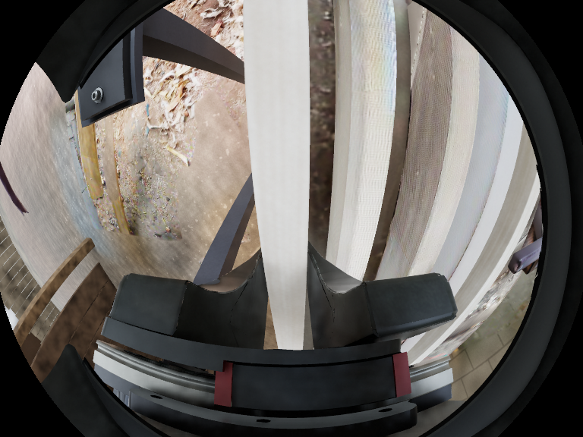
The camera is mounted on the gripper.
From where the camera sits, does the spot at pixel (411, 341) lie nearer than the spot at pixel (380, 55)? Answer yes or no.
no

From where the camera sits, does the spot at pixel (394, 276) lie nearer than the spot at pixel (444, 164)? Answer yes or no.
no

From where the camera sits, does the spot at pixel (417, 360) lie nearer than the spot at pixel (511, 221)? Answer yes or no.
no

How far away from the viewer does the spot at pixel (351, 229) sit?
Somewhere near 5.2 inches.

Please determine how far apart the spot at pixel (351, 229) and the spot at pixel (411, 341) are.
About 8.8 inches.

